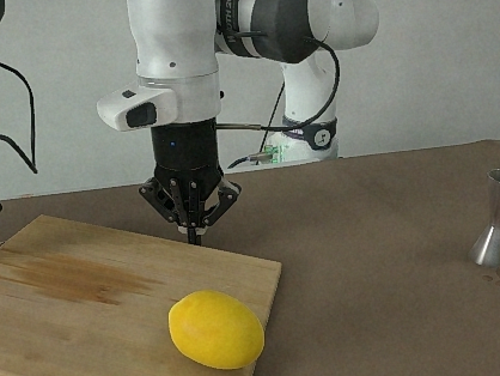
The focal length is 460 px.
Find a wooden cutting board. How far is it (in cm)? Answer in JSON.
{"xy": [109, 289], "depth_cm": 49.5}
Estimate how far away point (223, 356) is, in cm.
37.9
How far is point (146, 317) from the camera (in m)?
0.461
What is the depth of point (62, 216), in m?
0.694
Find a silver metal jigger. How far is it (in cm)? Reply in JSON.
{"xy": [485, 249], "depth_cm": 58.0}
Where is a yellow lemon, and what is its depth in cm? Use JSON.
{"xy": [203, 321], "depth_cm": 38.5}
